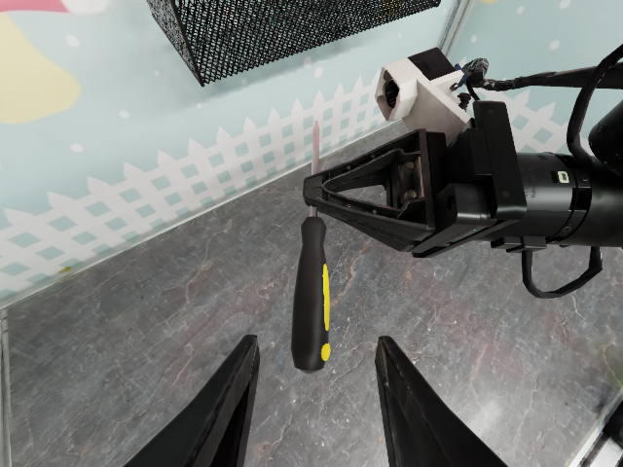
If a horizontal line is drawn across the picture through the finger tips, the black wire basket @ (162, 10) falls above it.
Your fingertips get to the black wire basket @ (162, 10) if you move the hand 0.152 m left, 0.166 m up and 0.255 m forward.
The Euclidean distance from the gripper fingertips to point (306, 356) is 0.038 m.
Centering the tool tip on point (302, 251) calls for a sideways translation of 0.008 m left.
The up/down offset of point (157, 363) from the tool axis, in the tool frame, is 0.302 m down.
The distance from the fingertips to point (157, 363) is 0.445 m.
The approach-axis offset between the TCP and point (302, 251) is 0.064 m.
